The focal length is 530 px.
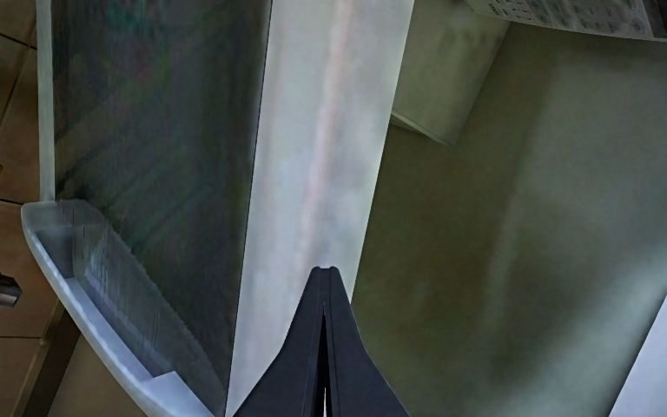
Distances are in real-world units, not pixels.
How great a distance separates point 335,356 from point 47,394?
5.116 feet

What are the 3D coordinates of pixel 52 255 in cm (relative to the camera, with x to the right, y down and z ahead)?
(-16.6, 2.8, 31.1)

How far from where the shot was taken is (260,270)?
0.18 metres

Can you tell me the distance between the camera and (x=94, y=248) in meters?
0.29

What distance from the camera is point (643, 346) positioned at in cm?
52.4

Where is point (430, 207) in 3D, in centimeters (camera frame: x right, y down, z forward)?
(13.7, -0.2, 74.8)

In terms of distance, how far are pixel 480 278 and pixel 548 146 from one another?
0.19 metres

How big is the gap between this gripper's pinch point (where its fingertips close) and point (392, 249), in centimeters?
65.6

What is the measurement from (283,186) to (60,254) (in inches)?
8.38

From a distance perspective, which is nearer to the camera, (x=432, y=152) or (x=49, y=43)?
(x=49, y=43)

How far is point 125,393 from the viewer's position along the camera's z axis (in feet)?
3.80

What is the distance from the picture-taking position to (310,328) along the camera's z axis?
101 mm

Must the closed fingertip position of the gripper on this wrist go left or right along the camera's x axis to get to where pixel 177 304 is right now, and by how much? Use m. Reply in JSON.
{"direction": "left", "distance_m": 0.065}

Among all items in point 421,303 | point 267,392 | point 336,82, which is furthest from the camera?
point 421,303

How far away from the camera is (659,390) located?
0.51m

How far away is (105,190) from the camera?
264 mm

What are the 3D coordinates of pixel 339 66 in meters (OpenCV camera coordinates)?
(0.002, -0.039, 0.143)

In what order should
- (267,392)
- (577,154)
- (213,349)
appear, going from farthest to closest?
1. (577,154)
2. (213,349)
3. (267,392)

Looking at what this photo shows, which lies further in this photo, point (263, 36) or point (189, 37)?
point (189, 37)

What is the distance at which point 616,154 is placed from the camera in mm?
605

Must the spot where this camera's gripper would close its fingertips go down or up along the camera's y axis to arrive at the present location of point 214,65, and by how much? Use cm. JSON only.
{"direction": "up", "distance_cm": 6.8}

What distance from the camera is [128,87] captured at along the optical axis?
8.98 inches

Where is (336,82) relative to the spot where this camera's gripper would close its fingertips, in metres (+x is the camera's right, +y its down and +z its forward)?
(0.002, -0.053, 0.020)

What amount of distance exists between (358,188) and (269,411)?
8.9cm

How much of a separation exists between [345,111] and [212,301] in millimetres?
99

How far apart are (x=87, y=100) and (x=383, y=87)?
0.18 meters

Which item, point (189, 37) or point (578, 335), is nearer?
point (189, 37)
